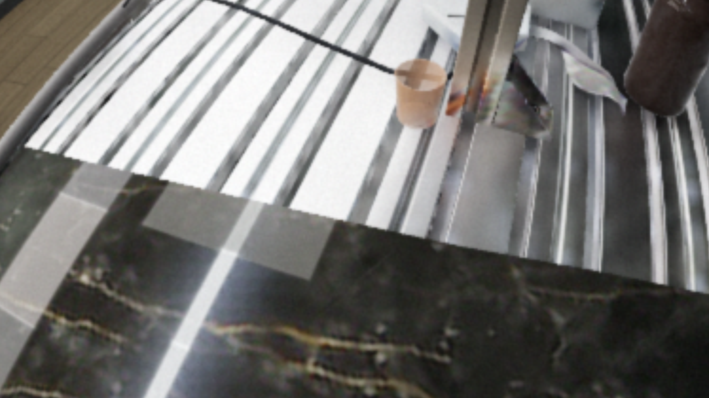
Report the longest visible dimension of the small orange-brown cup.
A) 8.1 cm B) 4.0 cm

B)

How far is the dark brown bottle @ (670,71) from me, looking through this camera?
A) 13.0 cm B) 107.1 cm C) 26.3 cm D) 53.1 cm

C)

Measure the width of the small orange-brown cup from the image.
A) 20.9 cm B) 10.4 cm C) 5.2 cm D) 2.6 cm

D)

